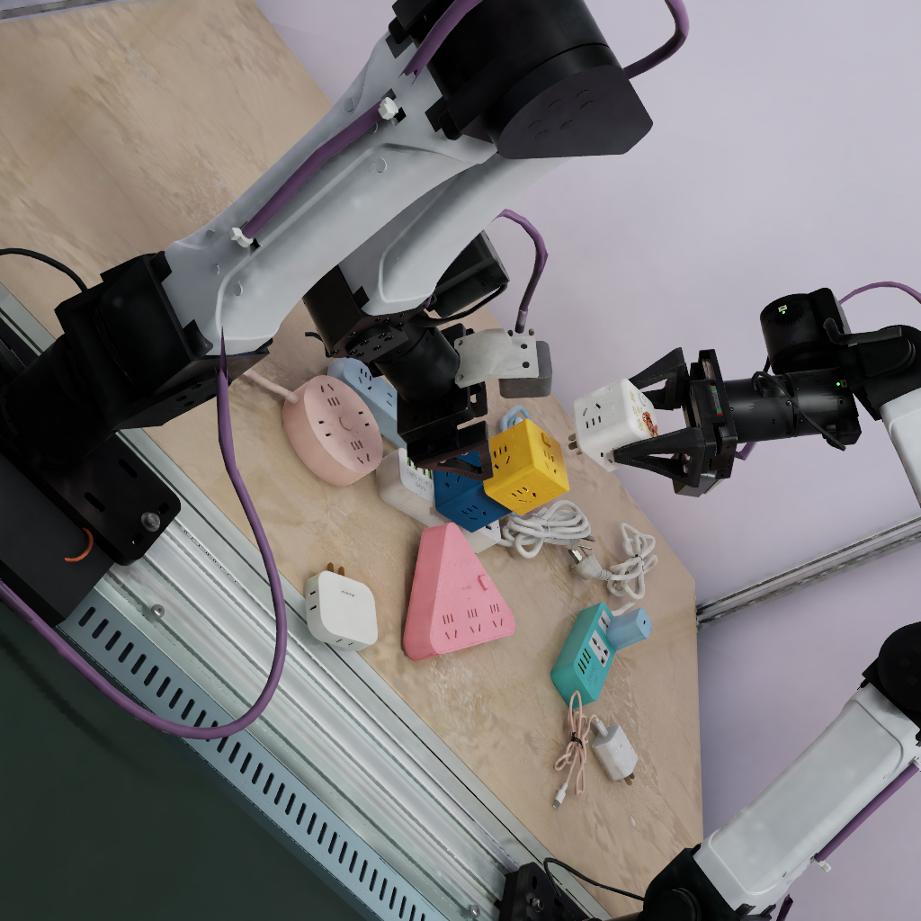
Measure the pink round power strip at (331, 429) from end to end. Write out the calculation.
Actual span ≈ 9.9 cm
Edge pixels: (306, 382), (358, 479)
Apparent span = √((358 − 306)² + (479 − 382)²) = 110 px
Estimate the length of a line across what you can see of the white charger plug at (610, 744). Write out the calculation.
Actual span ≈ 7.8 cm
Edge pixels: (596, 718), (632, 782)
Apparent span = √((632 − 596)² + (782 − 718)²) = 73 px
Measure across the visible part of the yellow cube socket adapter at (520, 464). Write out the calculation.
Actual span ≈ 7.9 cm
Edge pixels: (503, 431), (541, 504)
Apparent span = √((541 − 503)² + (504 − 431)²) = 82 px
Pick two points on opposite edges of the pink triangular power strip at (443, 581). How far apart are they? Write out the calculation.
Actual span ≈ 11.9 cm
Edge pixels: (428, 527), (463, 648)
Apparent span = √((463 − 428)² + (648 − 527)²) = 126 px
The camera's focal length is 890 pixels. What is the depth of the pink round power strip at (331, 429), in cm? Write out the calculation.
Distance from the camera = focal length × actual span ÷ apparent span = 890 × 9.9 ÷ 110 = 80.1 cm
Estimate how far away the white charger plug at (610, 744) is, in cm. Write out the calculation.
Distance from the camera = focal length × actual span ÷ apparent span = 890 × 7.8 ÷ 73 = 95.1 cm
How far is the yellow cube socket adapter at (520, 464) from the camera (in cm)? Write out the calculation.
Distance from the camera = focal length × actual span ÷ apparent span = 890 × 7.9 ÷ 82 = 85.7 cm
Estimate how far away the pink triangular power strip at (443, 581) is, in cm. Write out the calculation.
Distance from the camera = focal length × actual span ÷ apparent span = 890 × 11.9 ÷ 126 = 84.1 cm
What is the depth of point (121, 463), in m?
0.60
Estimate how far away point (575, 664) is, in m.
0.95
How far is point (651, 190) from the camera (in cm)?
118.3
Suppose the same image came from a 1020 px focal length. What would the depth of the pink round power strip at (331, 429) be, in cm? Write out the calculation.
Distance from the camera = focal length × actual span ÷ apparent span = 1020 × 9.9 ÷ 110 = 91.8 cm
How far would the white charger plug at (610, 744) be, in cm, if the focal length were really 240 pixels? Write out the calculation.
Distance from the camera = focal length × actual span ÷ apparent span = 240 × 7.8 ÷ 73 = 25.6 cm
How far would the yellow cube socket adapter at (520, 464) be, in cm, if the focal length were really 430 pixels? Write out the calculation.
Distance from the camera = focal length × actual span ÷ apparent span = 430 × 7.9 ÷ 82 = 41.4 cm
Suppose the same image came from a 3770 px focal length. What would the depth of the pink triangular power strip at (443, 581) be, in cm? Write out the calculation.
Distance from the camera = focal length × actual span ÷ apparent span = 3770 × 11.9 ÷ 126 = 356.1 cm
